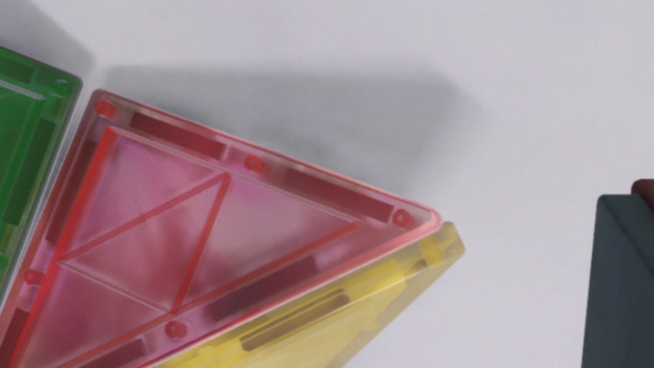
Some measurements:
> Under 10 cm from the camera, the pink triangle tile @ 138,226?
no
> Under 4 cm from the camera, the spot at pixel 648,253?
no
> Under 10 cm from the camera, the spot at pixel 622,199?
yes
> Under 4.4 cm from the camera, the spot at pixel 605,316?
no
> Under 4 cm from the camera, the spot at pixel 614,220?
no
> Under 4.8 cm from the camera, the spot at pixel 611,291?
no
